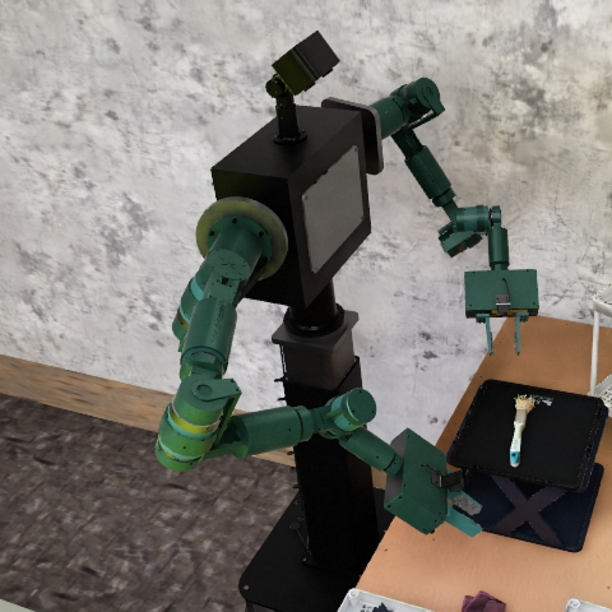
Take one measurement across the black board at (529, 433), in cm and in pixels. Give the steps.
Real size ≈ 25.1 cm
Edge pixels: (466, 420), (592, 446)
Size in the image = √((592 − 466)² + (446 − 420)²) = 129 px
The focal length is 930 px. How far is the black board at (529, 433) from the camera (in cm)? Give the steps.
Distance = focal length × real size / size in the image = 930 × 25.1 / 129 = 181.0 cm
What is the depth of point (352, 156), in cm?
189.1
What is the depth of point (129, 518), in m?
3.117
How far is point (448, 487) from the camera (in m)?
1.477
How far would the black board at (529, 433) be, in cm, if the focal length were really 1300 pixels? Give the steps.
Distance = focal length × real size / size in the image = 1300 × 25.1 / 129 = 252.9 cm
